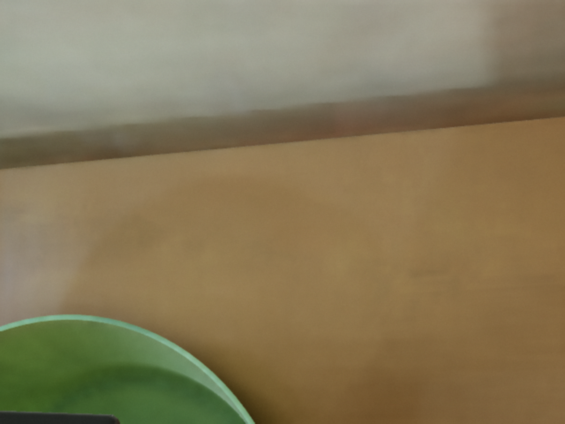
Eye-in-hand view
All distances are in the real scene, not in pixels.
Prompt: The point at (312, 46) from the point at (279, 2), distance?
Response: about 2.7 cm

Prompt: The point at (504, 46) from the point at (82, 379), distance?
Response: about 17.7 cm

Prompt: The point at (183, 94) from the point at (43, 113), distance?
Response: about 5.7 cm

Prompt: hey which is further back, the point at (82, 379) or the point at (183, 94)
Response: the point at (183, 94)

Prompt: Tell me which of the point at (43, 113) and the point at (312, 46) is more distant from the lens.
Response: the point at (43, 113)

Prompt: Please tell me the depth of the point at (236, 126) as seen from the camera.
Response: about 27.1 cm

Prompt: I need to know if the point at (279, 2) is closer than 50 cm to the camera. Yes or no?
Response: yes

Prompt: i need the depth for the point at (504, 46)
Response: about 22.0 cm

